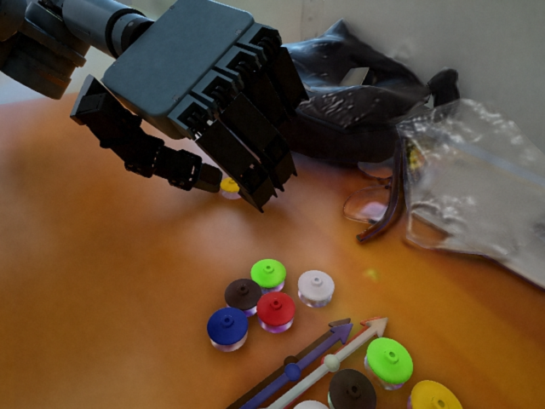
For this image, determine the depth of the blue plastic disc at [232, 322]. Report lengths in centimeters.
Answer: 19.0 cm
What's the z-distance of the clear plastic bag at [491, 175] from the camera? Report lengths in centimeters.
Answer: 29.2 cm
Give me the direct distance from the white arrow stick at [380, 326] to the brown arrow stick at [241, 400]. Report lengths in centimeters.
Answer: 9.2 cm
Guess how far the white arrow stick at [380, 326] is from the lens. Report lengths in centimeters.
Answer: 19.9 cm
Pixel [243, 90]: less than 42 cm from camera? (Y/N)
Answer: Y
